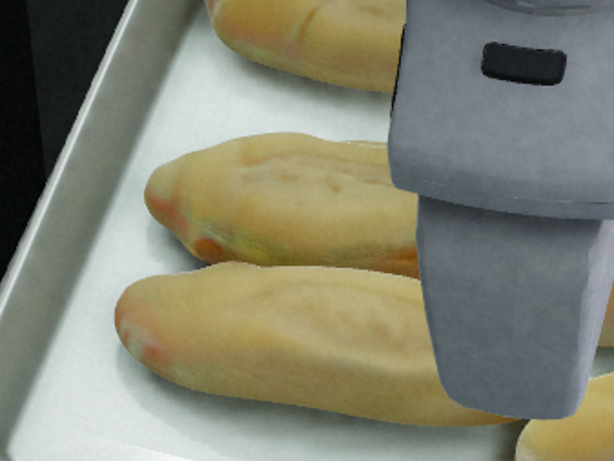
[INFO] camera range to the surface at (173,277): 5.1 feet.
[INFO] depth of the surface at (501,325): 3.8 feet.
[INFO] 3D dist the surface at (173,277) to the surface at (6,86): 2.3 feet.
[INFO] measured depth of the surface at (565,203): 3.7 feet.
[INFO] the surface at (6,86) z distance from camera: 7.3 feet.
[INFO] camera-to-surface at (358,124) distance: 5.3 feet.
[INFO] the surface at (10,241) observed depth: 7.7 feet.
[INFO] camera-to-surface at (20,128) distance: 7.4 feet.
